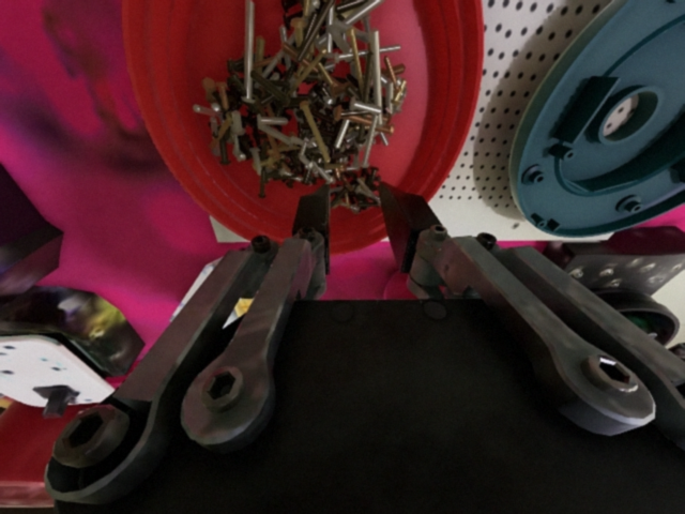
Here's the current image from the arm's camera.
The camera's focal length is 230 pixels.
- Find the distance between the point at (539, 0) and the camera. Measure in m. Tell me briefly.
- It's about 0.091 meters away.
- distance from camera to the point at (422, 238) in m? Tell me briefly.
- Around 0.070 meters.
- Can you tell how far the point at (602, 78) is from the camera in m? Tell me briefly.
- Its depth is about 0.090 meters.
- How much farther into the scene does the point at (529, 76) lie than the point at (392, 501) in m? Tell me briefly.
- Around 0.080 meters, I think.
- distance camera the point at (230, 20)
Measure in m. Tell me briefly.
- It's about 0.091 meters away.
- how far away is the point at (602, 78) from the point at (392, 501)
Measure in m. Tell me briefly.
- Roughly 0.153 meters in a straight line.
